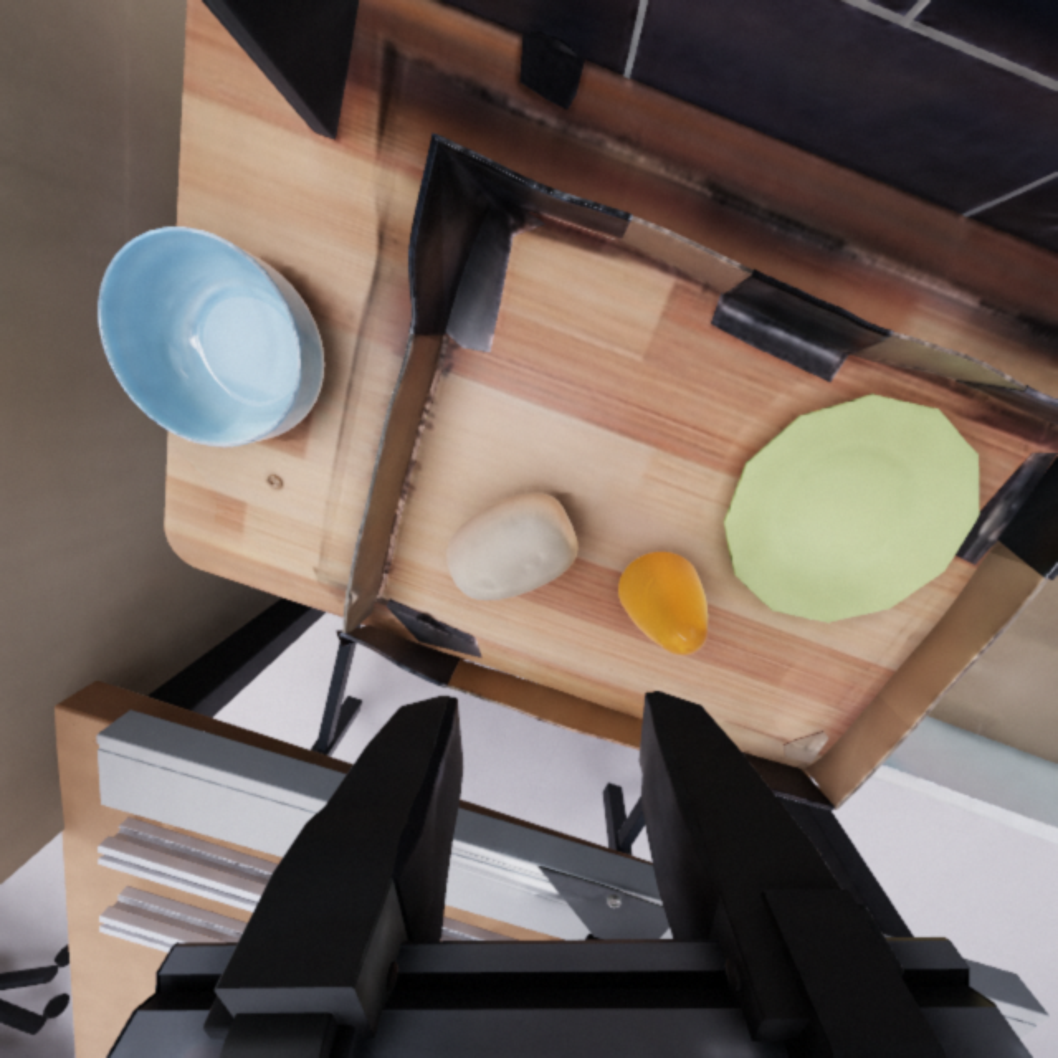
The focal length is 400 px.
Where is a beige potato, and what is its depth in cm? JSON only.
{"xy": [478, 557], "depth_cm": 15.3}
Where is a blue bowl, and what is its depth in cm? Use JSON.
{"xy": [252, 338], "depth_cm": 16.6}
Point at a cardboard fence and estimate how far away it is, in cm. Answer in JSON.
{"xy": [443, 232], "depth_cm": 14.1}
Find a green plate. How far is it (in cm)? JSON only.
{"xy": [814, 511], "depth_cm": 17.3}
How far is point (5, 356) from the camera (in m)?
0.183
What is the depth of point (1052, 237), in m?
0.135
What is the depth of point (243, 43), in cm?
10.7
